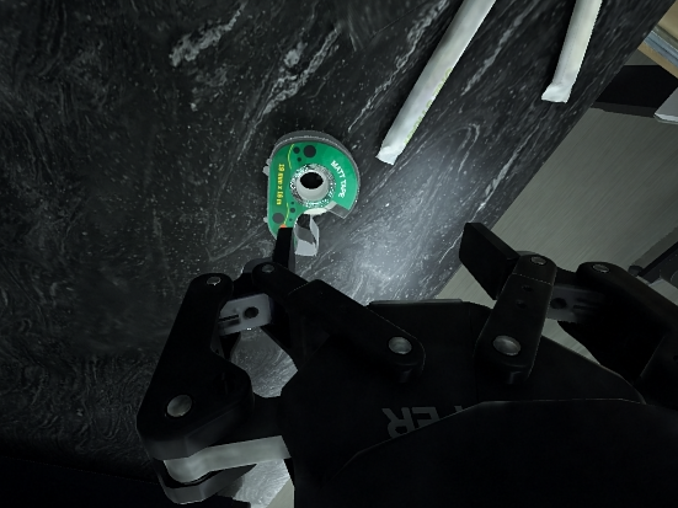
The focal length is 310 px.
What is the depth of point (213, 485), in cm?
7.2
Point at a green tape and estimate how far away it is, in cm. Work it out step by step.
Pixel: (329, 165)
Endpoints: (271, 233), (340, 141)
Apparent size = √((340 - 271)² + (233 - 141)²) = 115 px
True size ≈ 9.0 cm
Depth = focal length × true size / apparent size = 310 × 9.0 / 115 = 24.3 cm
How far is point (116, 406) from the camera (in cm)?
40.3
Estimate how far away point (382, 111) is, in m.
0.24
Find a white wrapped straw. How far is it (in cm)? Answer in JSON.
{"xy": [420, 95], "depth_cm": 21.7}
